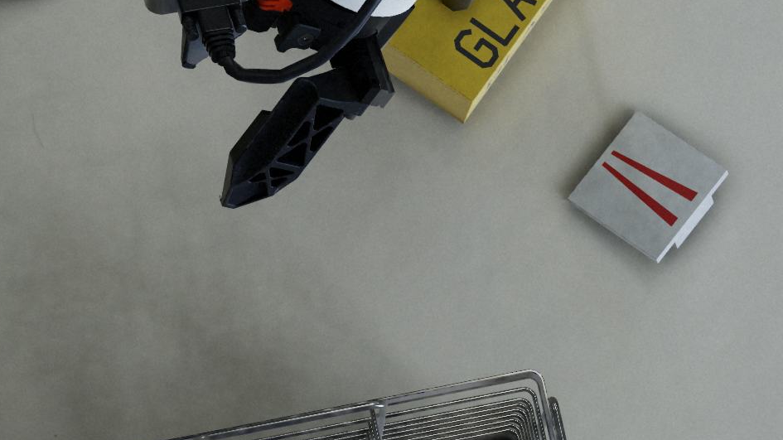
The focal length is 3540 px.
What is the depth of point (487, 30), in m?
1.49
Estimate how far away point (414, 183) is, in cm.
153.5
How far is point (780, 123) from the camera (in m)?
1.54
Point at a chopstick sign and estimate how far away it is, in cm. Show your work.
Pixel: (642, 175)
Opposite edges: (602, 155), (699, 221)
Apparent size = sqrt((699 - 602)**2 + (221 - 155)**2) = 117 px
Actual size ~ 5.1 cm
Distance from the camera = focal length * actual size / apparent size = 3540 * 5.1 / 117 = 154.3 cm
